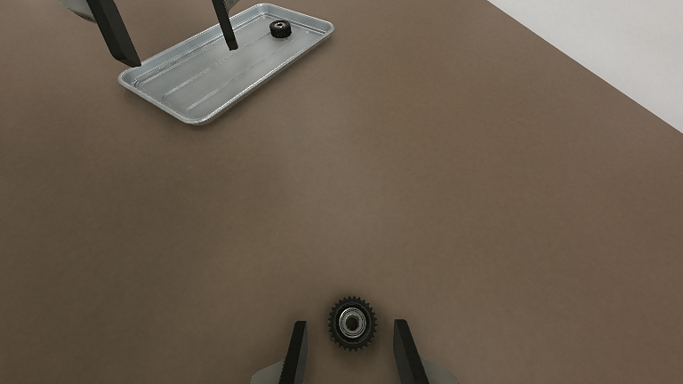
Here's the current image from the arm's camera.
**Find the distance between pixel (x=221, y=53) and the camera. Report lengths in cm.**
32.0 cm from the camera.

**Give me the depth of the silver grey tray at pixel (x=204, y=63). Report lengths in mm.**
The depth is 307 mm.

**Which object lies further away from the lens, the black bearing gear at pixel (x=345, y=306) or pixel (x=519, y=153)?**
Pixel (x=519, y=153), I'd say.

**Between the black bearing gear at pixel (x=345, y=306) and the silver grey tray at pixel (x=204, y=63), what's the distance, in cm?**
Straight line: 33.1 cm.

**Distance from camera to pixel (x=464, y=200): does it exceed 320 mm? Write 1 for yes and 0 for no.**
0

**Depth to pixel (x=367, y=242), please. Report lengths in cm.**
Maybe 17.9 cm.

